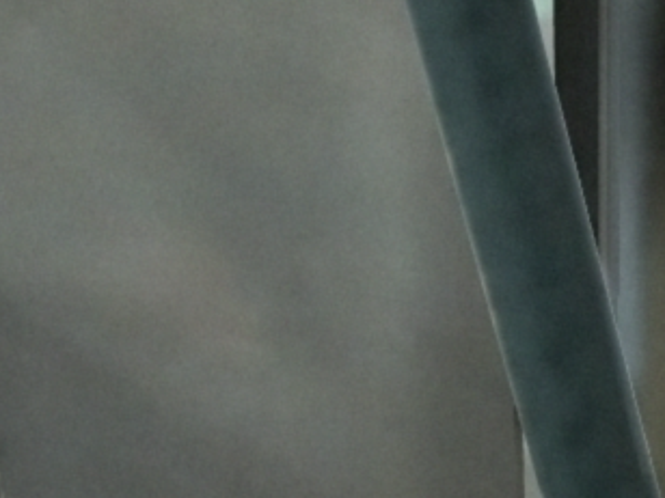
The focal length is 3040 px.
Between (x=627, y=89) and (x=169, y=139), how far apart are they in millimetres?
60

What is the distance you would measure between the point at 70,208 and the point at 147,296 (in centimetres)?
1.9

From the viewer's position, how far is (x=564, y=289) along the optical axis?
214 mm

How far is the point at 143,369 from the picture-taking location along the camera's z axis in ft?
1.394

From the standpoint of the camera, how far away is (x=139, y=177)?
400 mm

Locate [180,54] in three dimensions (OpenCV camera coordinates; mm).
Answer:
(-19, -25, 386)

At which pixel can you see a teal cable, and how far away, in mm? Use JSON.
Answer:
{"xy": [547, 335], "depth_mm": 216}

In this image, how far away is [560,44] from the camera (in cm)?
45.5

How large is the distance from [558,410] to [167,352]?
20.7cm

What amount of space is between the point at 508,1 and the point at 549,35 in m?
0.206

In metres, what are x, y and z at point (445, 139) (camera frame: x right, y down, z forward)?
(0.008, -0.008, 0.211)

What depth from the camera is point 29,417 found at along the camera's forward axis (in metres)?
0.432

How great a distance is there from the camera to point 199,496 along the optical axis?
1.450ft

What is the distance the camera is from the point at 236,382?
426mm

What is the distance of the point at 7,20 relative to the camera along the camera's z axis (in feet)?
1.258
